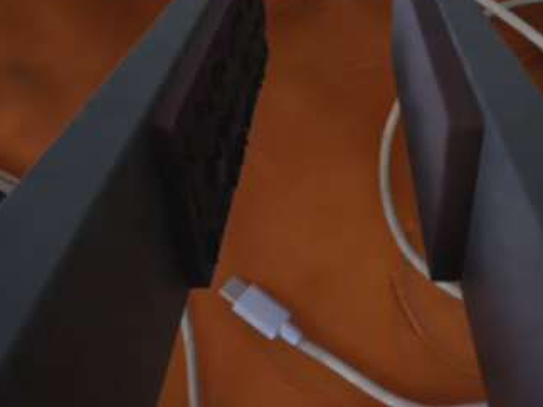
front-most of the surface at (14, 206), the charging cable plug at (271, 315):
the surface at (14, 206)
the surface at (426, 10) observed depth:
62 mm
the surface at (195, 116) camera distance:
52 mm
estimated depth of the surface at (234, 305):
197 mm
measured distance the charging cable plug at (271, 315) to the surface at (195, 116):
152 mm
